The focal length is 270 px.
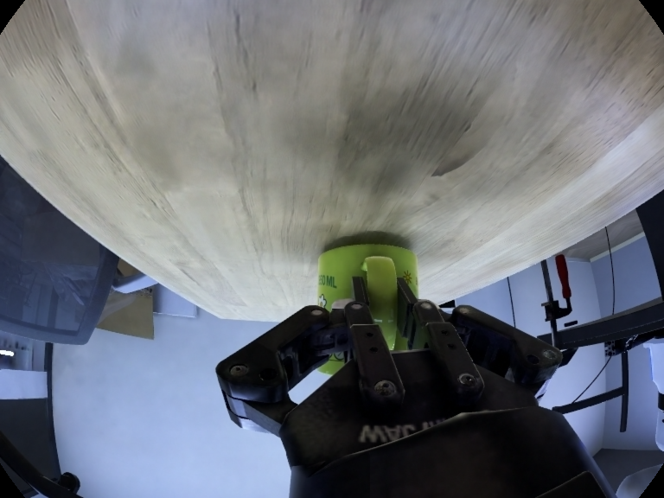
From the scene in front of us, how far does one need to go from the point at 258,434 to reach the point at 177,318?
0.892 meters

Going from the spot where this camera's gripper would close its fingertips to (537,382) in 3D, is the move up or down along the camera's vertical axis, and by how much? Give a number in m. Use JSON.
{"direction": "down", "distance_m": 0.024}

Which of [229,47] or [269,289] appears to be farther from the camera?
[269,289]

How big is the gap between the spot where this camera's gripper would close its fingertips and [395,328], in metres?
0.030

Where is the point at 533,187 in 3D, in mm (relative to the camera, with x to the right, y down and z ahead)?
(127, -39, 136)

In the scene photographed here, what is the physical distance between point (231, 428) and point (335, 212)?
1739 mm

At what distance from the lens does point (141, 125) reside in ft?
0.297

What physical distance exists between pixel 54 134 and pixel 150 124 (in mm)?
65

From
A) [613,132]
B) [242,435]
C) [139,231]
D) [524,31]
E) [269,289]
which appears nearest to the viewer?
[524,31]

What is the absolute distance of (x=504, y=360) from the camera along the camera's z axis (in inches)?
3.96

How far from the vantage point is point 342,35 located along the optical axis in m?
0.066

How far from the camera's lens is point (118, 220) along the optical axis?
16.7 centimetres

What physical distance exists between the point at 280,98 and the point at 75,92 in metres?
0.091

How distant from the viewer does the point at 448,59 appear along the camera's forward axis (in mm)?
70

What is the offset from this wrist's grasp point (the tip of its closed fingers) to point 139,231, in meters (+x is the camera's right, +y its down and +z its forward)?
(-0.189, -0.042, 0.017)

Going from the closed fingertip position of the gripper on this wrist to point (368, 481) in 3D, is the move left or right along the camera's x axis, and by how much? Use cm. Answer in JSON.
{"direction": "left", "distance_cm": 2.3}

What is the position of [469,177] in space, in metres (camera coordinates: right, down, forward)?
(0.075, -0.039, 0.134)

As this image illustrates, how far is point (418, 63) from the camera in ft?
0.242

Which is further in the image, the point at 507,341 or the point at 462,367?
the point at 507,341

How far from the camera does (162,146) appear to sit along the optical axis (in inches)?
4.14

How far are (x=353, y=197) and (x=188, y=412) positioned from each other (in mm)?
1811

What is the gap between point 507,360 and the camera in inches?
3.89

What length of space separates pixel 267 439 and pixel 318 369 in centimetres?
163.4

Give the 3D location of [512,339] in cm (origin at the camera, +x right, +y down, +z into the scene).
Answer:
(7.5, 3.8, 9.2)

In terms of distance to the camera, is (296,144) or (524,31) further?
(296,144)

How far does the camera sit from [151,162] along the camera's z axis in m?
0.115

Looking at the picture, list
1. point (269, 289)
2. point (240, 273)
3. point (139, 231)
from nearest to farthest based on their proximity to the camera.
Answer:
1. point (139, 231)
2. point (240, 273)
3. point (269, 289)
